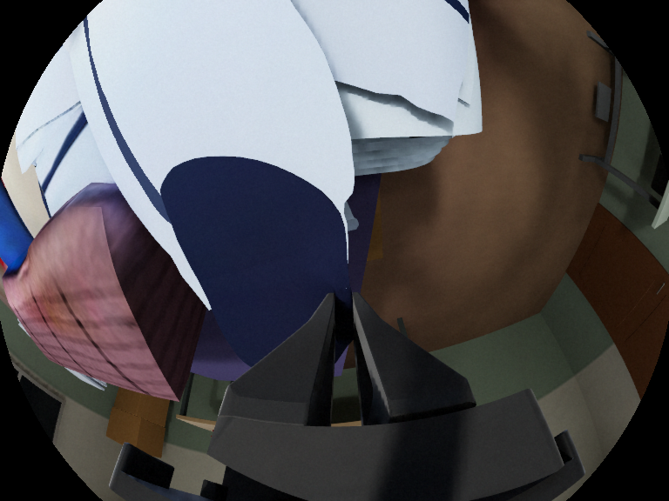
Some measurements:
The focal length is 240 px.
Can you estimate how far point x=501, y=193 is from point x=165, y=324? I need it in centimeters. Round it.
Roughly 153 centimeters
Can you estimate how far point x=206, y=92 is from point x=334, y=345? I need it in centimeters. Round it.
Roughly 13 centimeters
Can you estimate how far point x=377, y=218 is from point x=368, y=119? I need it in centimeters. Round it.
Roughly 61 centimeters
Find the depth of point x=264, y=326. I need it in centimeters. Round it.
Roughly 16 centimeters
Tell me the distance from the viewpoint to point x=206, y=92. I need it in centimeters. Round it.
Roughly 8 centimeters
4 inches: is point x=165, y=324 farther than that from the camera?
Yes
